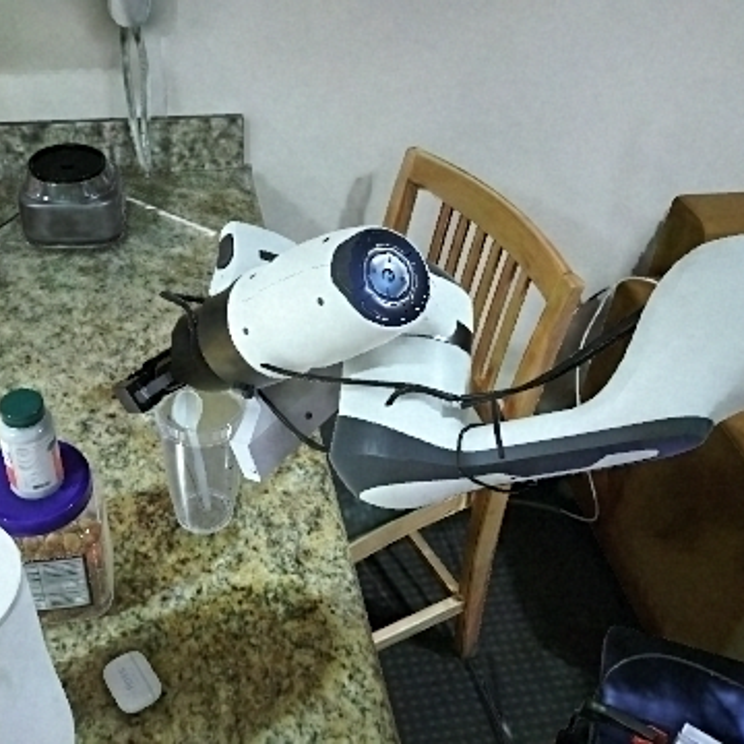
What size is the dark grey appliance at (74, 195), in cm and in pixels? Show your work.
Actual span: about 17.1 cm
Edge pixels: (16, 195), (126, 195)
Span in pixels = 126 - 16 = 110 px
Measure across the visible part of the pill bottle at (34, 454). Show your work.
Actual span: about 5.1 cm
Edge pixels: (4, 461), (59, 449)
Span in pixels = sqrt((59 - 4)^2 + (461 - 449)^2) = 56 px
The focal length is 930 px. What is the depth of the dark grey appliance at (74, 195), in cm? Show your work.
Depth = focal length * actual span / span in pixels = 930 * 17.1 / 110 = 144.6 cm
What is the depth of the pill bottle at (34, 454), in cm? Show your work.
Depth = focal length * actual span / span in pixels = 930 * 5.1 / 56 = 84.7 cm
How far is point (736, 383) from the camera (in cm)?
57.6
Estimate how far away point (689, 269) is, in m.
0.59
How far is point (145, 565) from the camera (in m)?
1.05
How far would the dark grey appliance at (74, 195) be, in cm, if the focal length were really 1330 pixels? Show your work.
Depth = focal length * actual span / span in pixels = 1330 * 17.1 / 110 = 206.8 cm
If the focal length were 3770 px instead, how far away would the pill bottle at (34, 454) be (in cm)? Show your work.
Depth = focal length * actual span / span in pixels = 3770 * 5.1 / 56 = 343.3 cm
